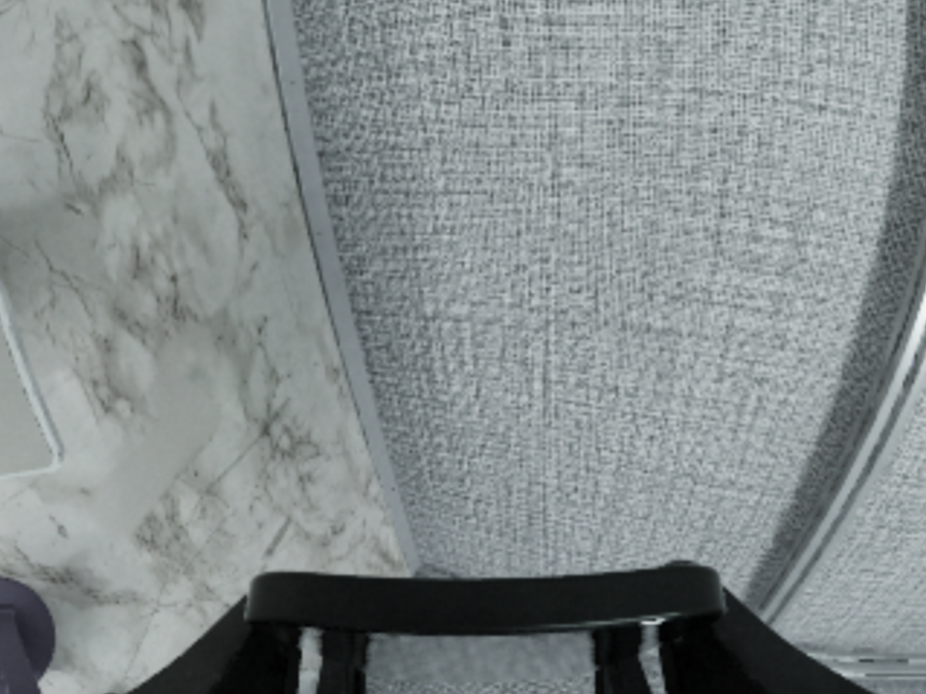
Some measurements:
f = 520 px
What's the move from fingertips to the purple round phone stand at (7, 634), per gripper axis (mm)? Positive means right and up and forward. (-239, -122, +22)
